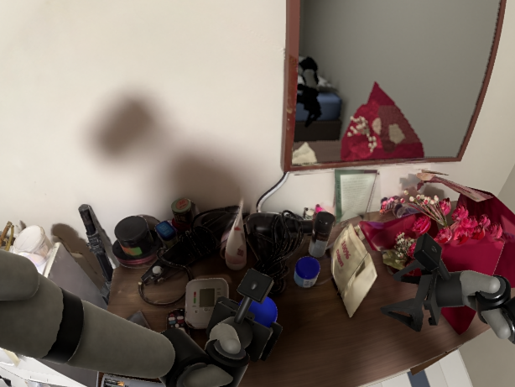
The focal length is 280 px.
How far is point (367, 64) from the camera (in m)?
0.477
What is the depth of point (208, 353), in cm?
30.0
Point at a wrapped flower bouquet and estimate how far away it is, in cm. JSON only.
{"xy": [485, 234], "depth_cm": 42.9}
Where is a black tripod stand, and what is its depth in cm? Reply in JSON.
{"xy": [90, 227], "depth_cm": 67.9}
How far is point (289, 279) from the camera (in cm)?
65.4
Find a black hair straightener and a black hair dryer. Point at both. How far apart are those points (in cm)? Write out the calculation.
Black hair straightener: pixel (211, 231), depth ≈ 71.5 cm
Black hair dryer: pixel (267, 235), depth ≈ 68.5 cm
Gap across the image ≈ 14.1 cm
Depth gap = 71.5 - 68.5 = 3.0 cm
Distance = sqrt(gap across the image^2 + depth gap^2) = sqrt(14.1^2 + 3.0^2) = 14.4 cm
